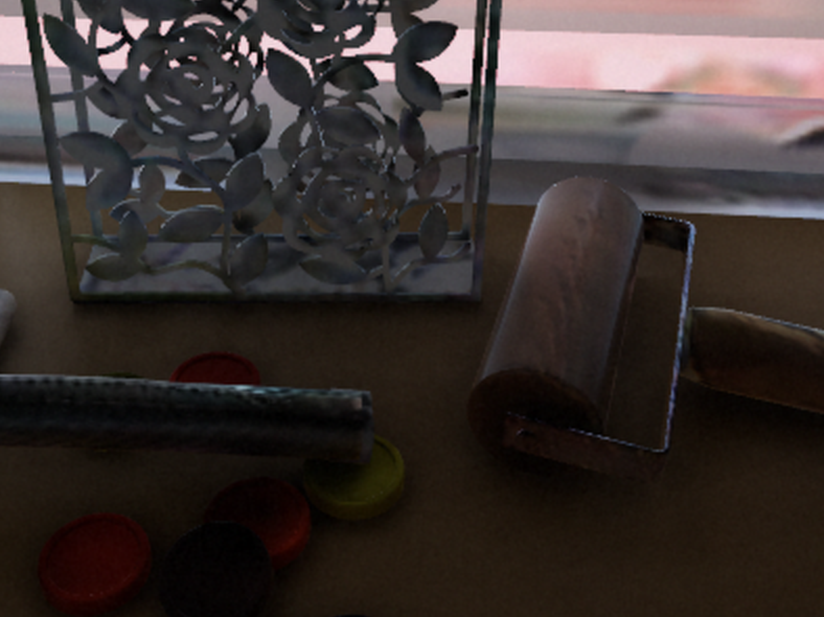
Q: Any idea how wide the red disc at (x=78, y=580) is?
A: 3.0 cm.
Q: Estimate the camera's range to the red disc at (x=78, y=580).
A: 29.9 cm.
